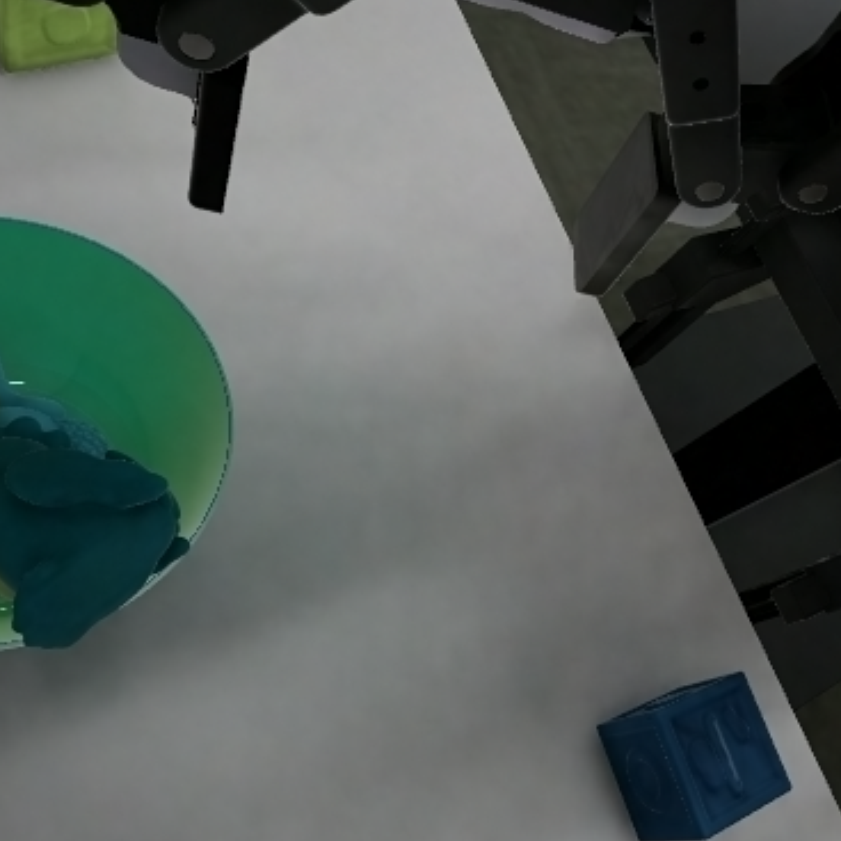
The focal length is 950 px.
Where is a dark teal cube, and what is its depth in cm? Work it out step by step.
Location: (732, 764)
Edges: (621, 793), (769, 731)
Size in pixels = √((769 - 621)² + (793 - 731)²) = 160 px
Real size ≈ 7.4 cm
Depth = focal length × real size / size in pixels = 950 × 7.4 / 160 = 43.9 cm
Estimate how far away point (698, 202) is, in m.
0.176
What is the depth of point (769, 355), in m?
1.397
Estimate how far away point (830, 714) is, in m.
1.435
